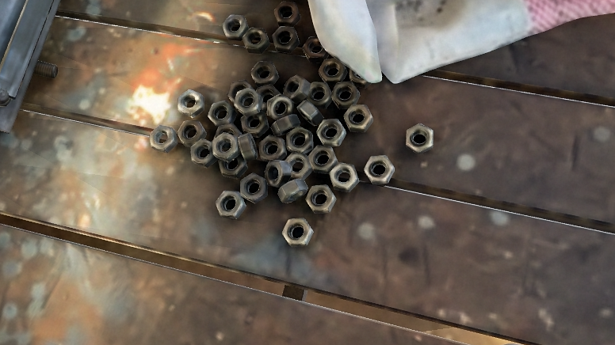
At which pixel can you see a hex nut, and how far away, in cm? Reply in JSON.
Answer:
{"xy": [223, 196], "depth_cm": 32.5}

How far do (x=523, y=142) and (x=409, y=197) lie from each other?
61 mm

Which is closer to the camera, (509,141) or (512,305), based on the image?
(512,305)

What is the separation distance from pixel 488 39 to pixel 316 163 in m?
0.11

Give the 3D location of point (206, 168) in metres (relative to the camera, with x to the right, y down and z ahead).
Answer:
(-0.053, -0.002, 0.338)

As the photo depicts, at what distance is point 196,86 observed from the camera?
353mm

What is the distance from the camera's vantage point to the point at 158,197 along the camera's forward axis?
1.110 feet

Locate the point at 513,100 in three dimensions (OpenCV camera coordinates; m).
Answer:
(0.102, -0.036, 0.322)

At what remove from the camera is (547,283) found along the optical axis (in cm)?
29.6

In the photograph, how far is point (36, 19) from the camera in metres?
0.34

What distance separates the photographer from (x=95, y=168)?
0.35 metres

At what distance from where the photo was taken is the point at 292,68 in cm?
34.6

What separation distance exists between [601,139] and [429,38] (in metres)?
0.10

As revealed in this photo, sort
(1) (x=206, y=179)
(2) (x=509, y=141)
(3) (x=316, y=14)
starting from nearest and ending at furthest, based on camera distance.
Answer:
(3) (x=316, y=14) < (2) (x=509, y=141) < (1) (x=206, y=179)

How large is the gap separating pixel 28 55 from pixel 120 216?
98 mm

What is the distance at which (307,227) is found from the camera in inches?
12.36

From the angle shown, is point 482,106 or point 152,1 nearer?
point 482,106

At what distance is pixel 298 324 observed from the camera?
12.17 inches
